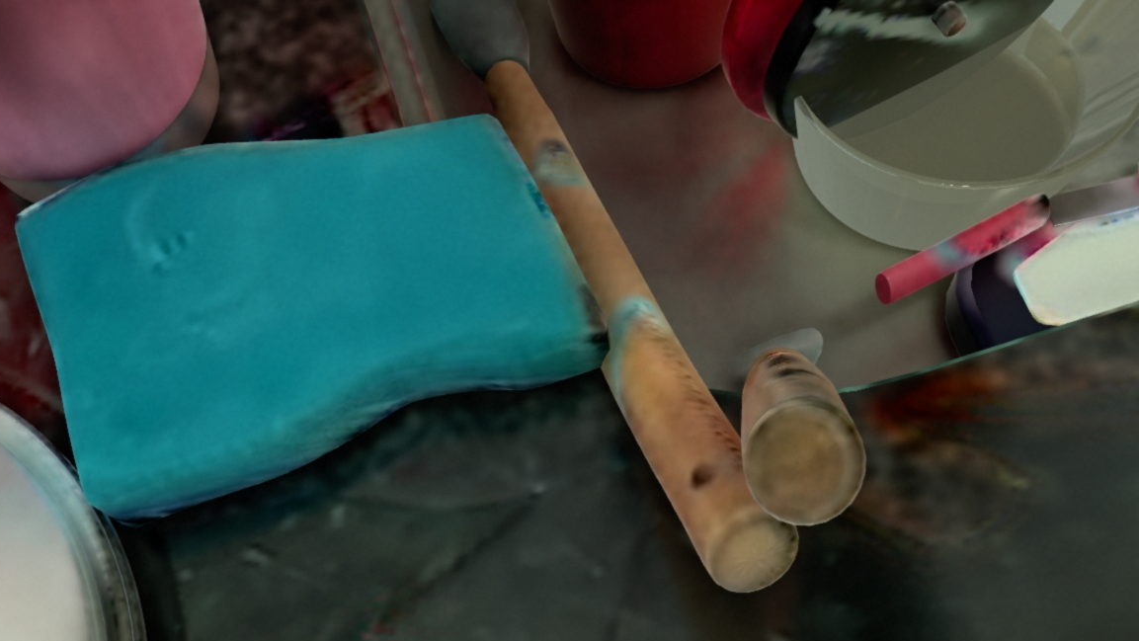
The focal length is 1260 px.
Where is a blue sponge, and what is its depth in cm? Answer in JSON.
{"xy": [246, 282], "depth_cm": 27.1}
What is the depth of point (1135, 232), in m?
0.389
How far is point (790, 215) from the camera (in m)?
0.433
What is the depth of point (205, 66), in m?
0.300
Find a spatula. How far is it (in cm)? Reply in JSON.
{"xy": [809, 459], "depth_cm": 18.0}
